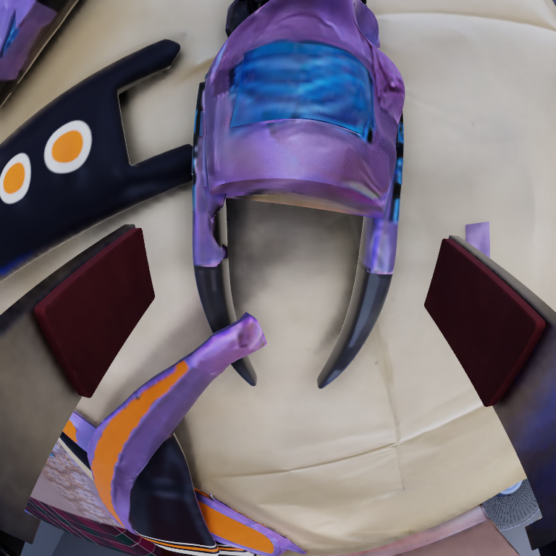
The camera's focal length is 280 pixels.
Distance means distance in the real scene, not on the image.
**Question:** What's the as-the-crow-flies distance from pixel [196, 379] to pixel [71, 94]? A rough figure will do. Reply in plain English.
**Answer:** roughly 13 centimeters

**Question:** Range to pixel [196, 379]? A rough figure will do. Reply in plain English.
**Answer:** I'd estimate 9 centimeters.

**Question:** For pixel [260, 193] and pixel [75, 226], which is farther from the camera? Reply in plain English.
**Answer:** The farther one is pixel [75, 226].

